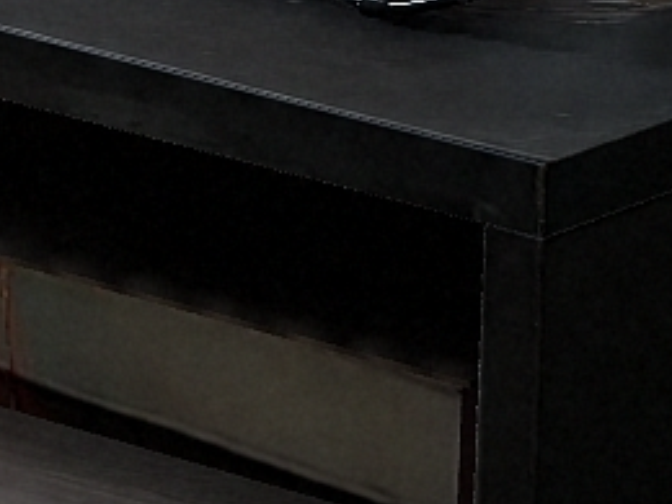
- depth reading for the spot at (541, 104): 103.7 centimetres
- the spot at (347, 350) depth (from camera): 105.5 centimetres
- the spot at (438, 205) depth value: 102.0 centimetres
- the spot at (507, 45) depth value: 107.1 centimetres
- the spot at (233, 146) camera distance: 104.4 centimetres
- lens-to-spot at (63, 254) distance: 109.9 centimetres
